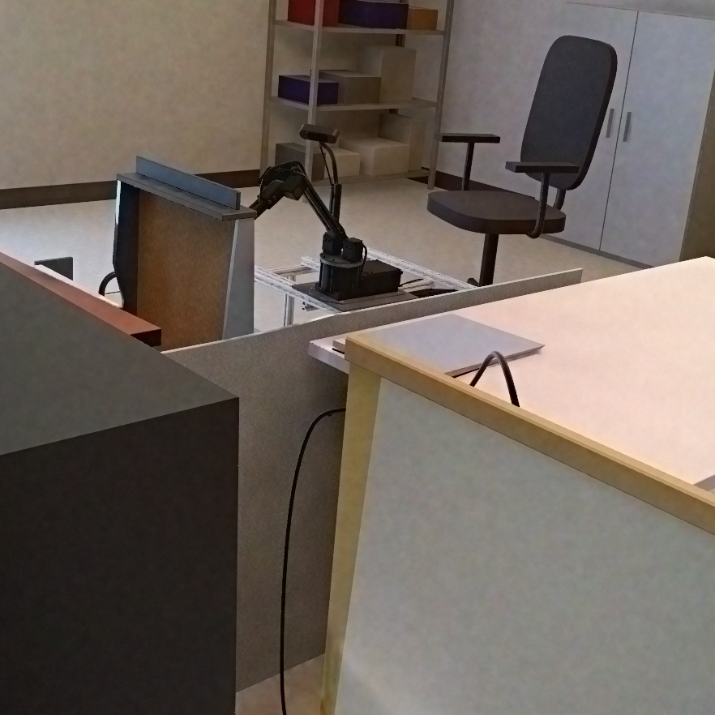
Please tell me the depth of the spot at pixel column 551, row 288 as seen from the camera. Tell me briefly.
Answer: About 2.36 m from the camera.
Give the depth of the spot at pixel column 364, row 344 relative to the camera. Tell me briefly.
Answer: Somewhere near 1.07 m.
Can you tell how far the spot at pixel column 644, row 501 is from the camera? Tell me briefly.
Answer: About 0.86 m.
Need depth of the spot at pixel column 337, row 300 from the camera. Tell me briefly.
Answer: Approximately 2.44 m.
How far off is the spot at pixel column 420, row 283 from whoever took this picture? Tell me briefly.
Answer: Its depth is about 2.75 m.
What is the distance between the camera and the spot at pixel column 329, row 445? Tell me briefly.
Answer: About 2.05 m from the camera.
